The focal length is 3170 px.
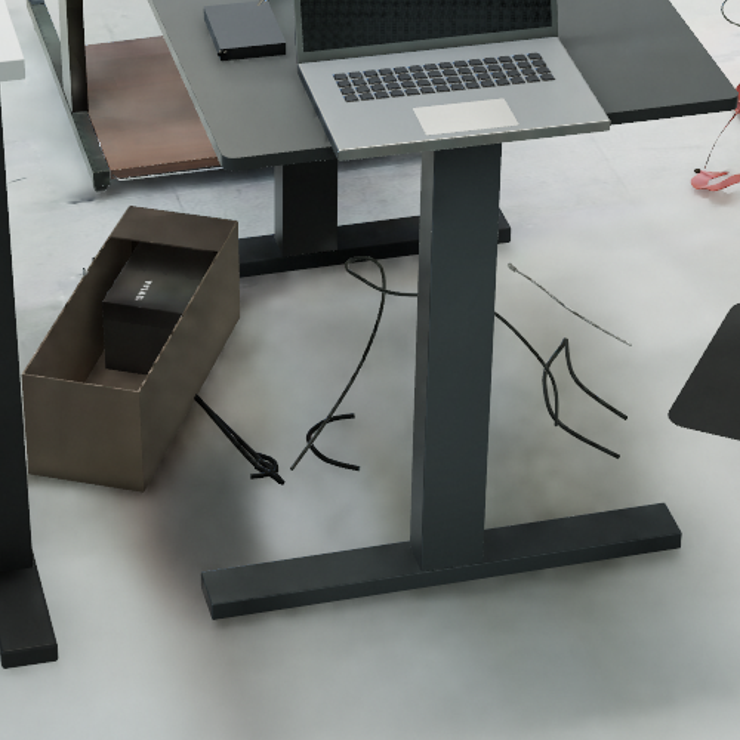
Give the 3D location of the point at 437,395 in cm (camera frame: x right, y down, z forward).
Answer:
(8.1, 3.1, 381.6)

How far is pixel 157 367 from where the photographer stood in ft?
13.546

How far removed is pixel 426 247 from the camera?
3.719m

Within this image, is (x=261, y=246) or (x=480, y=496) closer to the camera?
(x=480, y=496)

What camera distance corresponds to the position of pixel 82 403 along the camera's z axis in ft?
13.440

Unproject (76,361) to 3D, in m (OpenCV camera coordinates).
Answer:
(-0.399, -0.011, 4.309)

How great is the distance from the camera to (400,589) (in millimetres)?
3966

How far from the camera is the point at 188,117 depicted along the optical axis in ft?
16.041

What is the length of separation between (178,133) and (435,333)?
118.8 cm

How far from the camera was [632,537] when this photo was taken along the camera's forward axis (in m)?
4.020

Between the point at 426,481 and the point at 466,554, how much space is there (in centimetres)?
13.2

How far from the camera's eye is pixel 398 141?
346.1cm

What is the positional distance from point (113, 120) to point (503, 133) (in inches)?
59.33

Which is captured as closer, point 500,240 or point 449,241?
point 449,241

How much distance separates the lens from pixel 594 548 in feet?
13.150

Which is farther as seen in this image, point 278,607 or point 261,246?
point 261,246

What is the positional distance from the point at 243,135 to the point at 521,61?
34.8 centimetres

